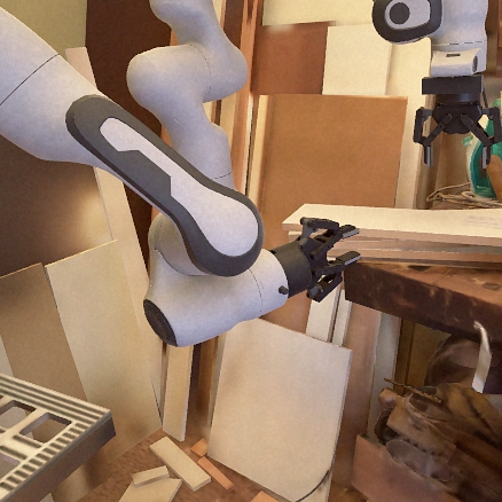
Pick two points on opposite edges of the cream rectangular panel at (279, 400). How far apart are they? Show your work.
Actual size ≈ 45.5 cm
Endpoints: (265, 487), (292, 329)
Apparent size = √((292 - 265)² + (487 - 329)²) = 160 px
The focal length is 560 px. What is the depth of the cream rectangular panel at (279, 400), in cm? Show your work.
Depth = focal length · actual size / apparent size = 560 · 45.5 / 160 = 159.2 cm
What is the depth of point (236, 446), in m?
1.645
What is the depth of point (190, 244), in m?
0.612
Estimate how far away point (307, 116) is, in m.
1.579
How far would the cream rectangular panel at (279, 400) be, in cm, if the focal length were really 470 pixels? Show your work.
Depth = focal length · actual size / apparent size = 470 · 45.5 / 160 = 133.7 cm
